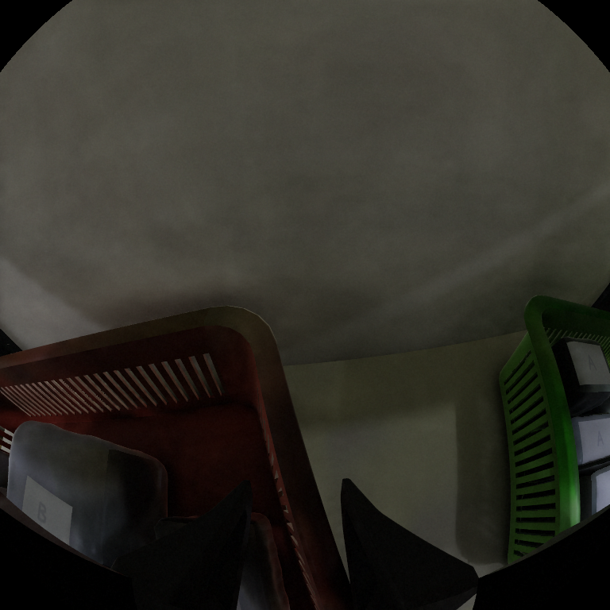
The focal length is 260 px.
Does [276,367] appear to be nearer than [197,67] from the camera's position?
No

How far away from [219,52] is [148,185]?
0.229 feet

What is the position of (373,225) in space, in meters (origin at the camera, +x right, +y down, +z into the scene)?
(0.038, -0.043, 0.137)

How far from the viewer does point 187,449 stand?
0.175 meters

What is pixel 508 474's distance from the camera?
15.0 centimetres

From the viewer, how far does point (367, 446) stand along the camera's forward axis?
183 mm

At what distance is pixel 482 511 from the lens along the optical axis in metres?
0.134

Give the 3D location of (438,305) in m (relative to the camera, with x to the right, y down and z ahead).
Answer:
(0.109, 0.000, 0.198)

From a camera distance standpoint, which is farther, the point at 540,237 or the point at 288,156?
the point at 540,237

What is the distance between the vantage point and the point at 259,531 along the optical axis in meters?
0.103

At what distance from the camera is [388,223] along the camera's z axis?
0.136m

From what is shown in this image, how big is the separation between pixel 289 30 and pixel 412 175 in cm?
8.9

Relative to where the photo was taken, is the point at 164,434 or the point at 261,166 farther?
the point at 164,434

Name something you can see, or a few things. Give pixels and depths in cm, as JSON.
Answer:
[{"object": "green plastic basket", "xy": [543, 357], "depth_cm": 13.0}]

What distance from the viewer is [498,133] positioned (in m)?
0.092

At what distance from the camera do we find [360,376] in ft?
0.737

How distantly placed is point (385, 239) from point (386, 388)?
0.441 feet

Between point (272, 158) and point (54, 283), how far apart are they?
0.184m
